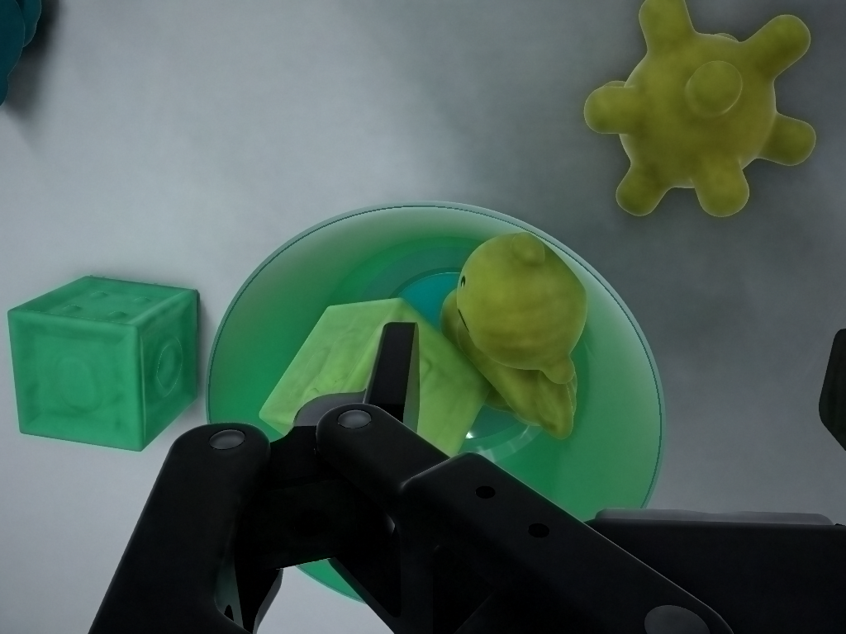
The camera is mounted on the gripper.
Question: how wide is the green block near <68, 364>, more than 18cm?
Answer: no

Question: Could you figure out which of the green block near <68, 364> and the yellow toy near <504, 320> is farther away?
Answer: the green block

Question: What's the camera depth reading for the yellow spiky toy near <704, 131>?
Answer: 22.9cm

